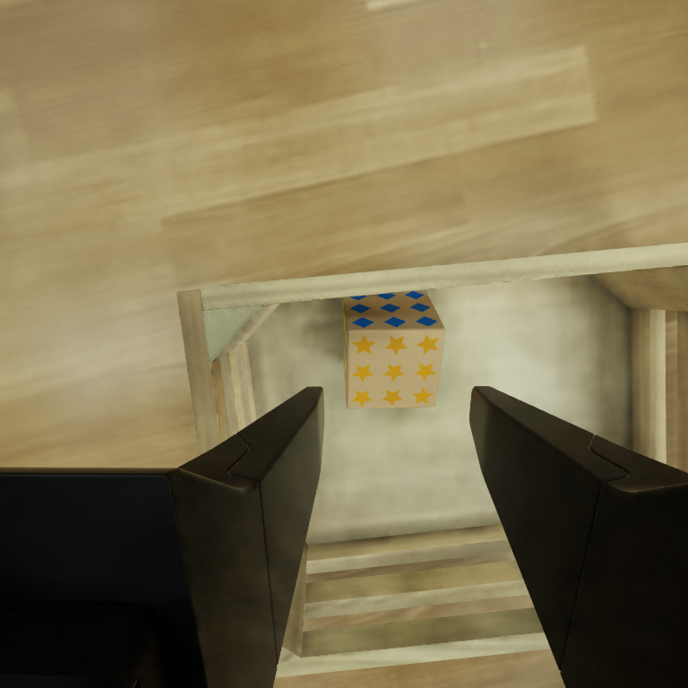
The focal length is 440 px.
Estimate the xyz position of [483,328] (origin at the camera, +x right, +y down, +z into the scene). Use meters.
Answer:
(0.054, -0.006, 0.171)

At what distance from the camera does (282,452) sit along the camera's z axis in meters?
0.072

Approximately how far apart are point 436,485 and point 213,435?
0.101 meters

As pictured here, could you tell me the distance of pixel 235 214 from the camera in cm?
16.6

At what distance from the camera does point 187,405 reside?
0.175 metres

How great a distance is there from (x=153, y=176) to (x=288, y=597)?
0.489 ft

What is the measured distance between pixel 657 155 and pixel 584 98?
0.118ft

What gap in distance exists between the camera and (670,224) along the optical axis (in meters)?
0.173

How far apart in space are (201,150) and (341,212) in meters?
0.056

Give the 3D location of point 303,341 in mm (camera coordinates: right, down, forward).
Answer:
(-16, -1, 169)

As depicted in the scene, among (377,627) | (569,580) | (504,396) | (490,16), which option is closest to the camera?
(569,580)

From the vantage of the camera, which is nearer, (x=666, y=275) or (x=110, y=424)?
(x=666, y=275)

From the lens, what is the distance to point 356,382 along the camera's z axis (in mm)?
140

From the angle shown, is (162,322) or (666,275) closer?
(666,275)

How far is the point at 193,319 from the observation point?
111 millimetres

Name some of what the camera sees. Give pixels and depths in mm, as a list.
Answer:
- small patterned cube (385, 377): 140 mm

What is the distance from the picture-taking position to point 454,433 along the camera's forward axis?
0.176m

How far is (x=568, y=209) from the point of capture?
0.171 metres
